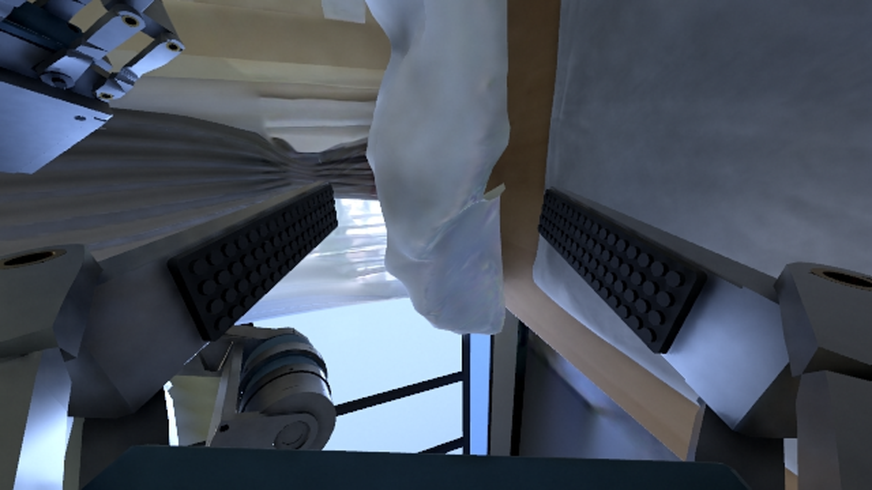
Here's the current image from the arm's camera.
Tell me the along-axis distance from the gripper's tips to the spot at pixel <577, 338>. In mm, please. Digits only.
82
How much should the claw move across and up or down to aim at the spot at pixel <577, 338> (mm)?
right 151, down 174
Is the spot at pixel <15, 119> left or right of the gripper, and by how much (mm)?
left 233
Is the spot at pixel <789, 117> to your left, gripper-wise?
nope
After a 40 mm push forward along its pointing axis, is the end effector still shy of the spot at pixel <15, 119>?
nope
